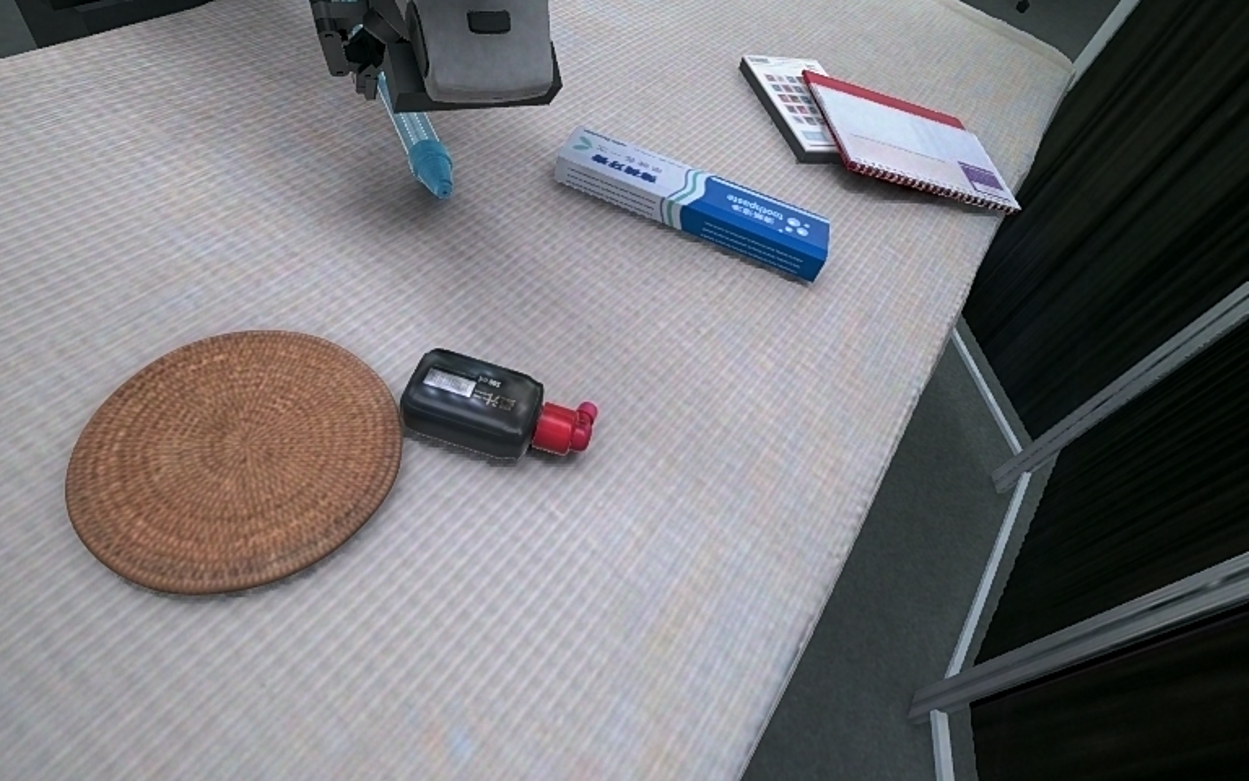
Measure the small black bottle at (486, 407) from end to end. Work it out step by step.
True span ≈ 7.6 cm
Endpoints: (408, 383), (538, 424)
Apparent span = √((538 - 408)² + (424 - 383)²) = 136 px
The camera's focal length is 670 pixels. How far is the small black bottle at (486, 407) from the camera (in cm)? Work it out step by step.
Distance from the camera = focal length · true span / apparent span = 670 · 7.6 / 136 = 37.4 cm
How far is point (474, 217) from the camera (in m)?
0.51
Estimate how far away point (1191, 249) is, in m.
1.07
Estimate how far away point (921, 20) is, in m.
0.95
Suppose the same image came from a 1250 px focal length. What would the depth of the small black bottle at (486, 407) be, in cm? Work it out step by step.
Distance from the camera = focal length · true span / apparent span = 1250 · 7.6 / 136 = 69.9 cm
